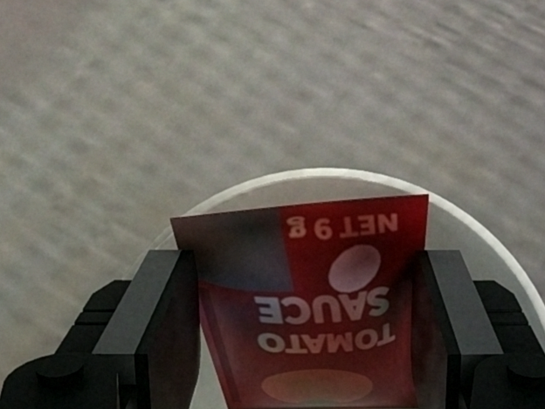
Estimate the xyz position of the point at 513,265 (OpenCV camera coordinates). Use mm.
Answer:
(41, 10, 151)

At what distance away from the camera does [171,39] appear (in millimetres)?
297

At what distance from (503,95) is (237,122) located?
0.085m

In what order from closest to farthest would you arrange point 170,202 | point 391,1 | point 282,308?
point 282,308, point 170,202, point 391,1

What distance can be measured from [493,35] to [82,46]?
13.6cm

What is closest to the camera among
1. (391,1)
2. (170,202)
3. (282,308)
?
(282,308)

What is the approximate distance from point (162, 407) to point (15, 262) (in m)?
0.167

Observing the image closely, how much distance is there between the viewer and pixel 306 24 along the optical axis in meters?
0.296

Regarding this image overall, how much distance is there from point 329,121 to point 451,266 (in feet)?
0.512

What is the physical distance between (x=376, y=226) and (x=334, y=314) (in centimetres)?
1.9

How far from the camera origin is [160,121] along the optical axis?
0.286 meters

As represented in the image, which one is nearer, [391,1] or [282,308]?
[282,308]

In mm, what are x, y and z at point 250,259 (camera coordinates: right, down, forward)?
(-3, 8, 138)

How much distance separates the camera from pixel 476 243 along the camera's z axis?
0.512 feet

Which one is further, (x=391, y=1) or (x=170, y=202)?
(x=391, y=1)

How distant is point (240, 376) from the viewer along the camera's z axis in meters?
0.163

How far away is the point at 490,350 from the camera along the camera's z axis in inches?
4.14

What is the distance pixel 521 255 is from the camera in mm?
260

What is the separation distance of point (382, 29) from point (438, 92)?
30 millimetres

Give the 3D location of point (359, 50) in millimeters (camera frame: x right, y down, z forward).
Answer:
(29, -51, 291)

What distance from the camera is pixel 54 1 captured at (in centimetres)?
30.6

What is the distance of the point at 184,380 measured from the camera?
0.133m
